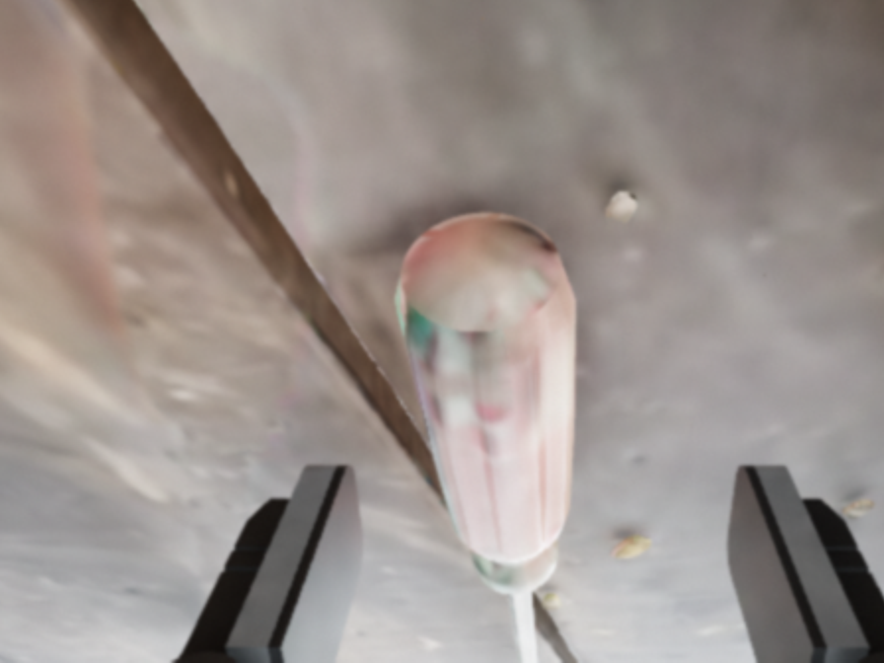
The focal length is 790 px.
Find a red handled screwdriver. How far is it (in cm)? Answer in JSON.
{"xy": [510, 395], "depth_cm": 10.0}
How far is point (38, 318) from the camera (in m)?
0.130
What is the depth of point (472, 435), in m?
0.109
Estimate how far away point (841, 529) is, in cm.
11.6
